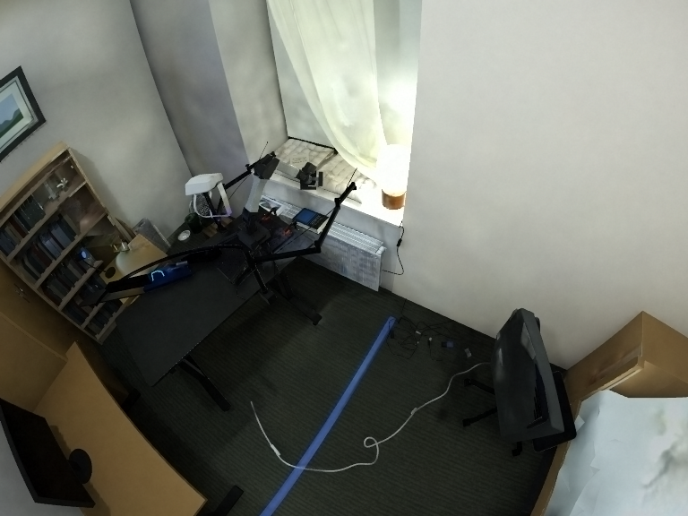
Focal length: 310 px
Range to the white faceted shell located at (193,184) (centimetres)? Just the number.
155

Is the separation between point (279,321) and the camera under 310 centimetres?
yes

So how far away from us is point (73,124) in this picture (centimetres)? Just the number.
157

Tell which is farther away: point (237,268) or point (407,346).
point (407,346)

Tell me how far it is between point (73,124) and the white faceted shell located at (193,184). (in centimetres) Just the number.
135

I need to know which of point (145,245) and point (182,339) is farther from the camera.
point (145,245)

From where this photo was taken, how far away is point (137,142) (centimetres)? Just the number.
217

